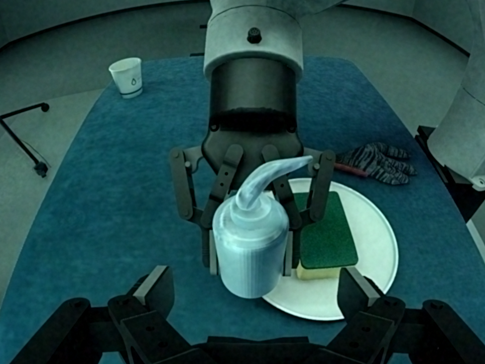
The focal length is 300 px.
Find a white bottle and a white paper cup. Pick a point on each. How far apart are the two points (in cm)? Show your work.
White bottle: pixel (255, 256), depth ~ 19.3 cm
White paper cup: pixel (127, 77), depth ~ 55.2 cm
Gap in the image plane ~ 41.8 cm
Depth gap = 55.2 - 19.3 = 35.9 cm
Total distance = sqrt(gap in the image plane**2 + depth gap**2) = sqrt(41.8**2 + 35.9**2) = 55.1 cm
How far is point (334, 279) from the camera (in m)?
0.32
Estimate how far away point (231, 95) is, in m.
0.21
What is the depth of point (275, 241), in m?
0.19
